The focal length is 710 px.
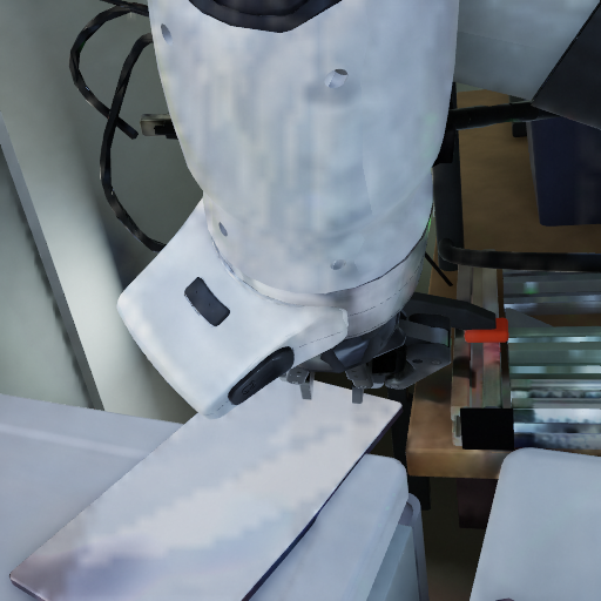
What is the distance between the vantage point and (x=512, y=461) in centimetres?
50.5

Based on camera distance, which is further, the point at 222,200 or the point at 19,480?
the point at 19,480

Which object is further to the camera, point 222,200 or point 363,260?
point 363,260

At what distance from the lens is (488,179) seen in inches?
40.99

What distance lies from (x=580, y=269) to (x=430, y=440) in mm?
208

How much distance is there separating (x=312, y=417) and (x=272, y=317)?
32.3 cm

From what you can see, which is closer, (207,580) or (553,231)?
(207,580)

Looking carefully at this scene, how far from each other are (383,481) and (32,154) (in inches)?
40.98

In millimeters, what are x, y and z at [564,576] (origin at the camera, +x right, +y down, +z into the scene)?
(154, 161, 413)

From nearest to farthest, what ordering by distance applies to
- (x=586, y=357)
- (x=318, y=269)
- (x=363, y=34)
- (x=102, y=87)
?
1. (x=363, y=34)
2. (x=318, y=269)
3. (x=586, y=357)
4. (x=102, y=87)

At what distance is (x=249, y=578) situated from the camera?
1.444ft

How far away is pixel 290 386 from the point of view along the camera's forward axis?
24.42 inches

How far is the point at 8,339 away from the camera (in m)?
1.306

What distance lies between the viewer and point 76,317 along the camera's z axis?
1.426 meters

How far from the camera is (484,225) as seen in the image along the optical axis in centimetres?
89.7

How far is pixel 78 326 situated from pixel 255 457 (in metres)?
0.982

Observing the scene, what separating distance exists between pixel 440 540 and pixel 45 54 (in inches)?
51.50

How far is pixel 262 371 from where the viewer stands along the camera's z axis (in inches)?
10.84

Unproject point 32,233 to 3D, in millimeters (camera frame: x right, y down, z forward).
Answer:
(-507, -128, 1342)

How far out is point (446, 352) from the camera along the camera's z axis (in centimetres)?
38.2

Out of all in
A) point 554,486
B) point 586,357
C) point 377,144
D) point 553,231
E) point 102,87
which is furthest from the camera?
point 102,87

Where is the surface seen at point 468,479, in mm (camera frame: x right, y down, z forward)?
(134, 142, 564)

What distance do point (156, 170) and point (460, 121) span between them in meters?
1.375
